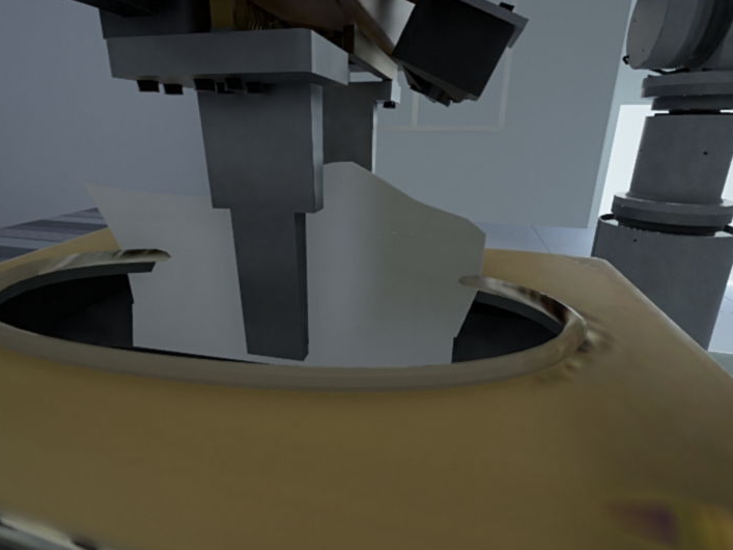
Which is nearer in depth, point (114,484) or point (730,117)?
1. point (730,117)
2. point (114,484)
2
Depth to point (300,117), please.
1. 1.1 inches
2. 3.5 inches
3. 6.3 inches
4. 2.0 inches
2
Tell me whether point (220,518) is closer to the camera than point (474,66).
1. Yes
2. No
1
